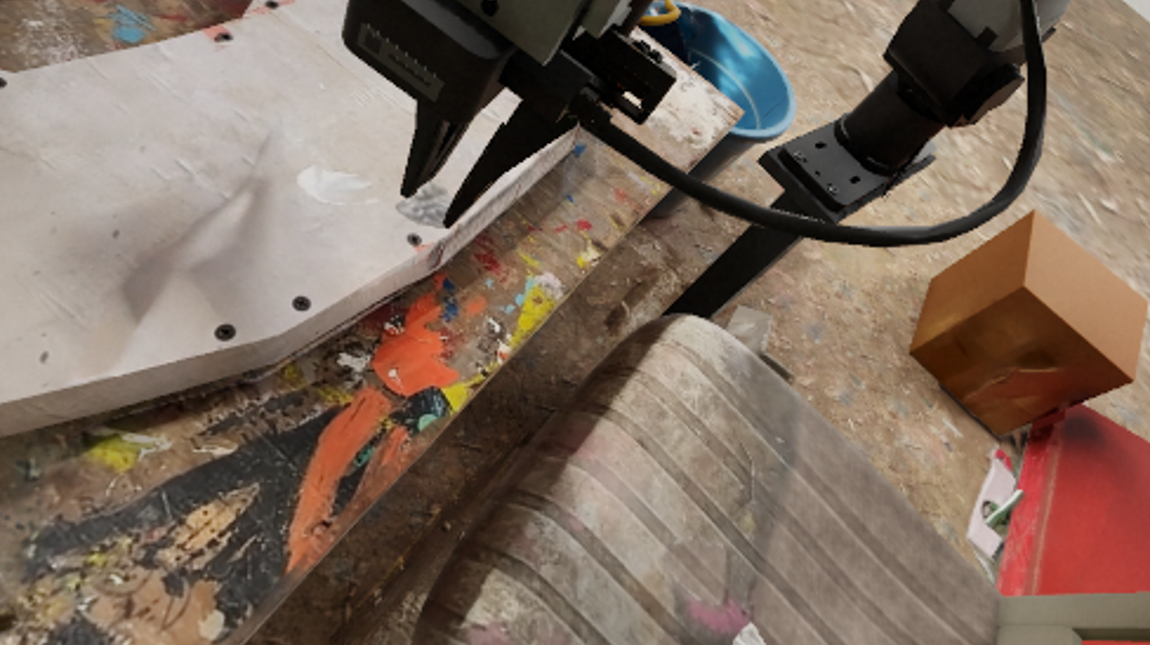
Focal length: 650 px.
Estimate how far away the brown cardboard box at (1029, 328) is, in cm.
117.3
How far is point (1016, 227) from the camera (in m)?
1.239
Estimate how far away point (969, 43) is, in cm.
43.8
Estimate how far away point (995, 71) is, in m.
0.452
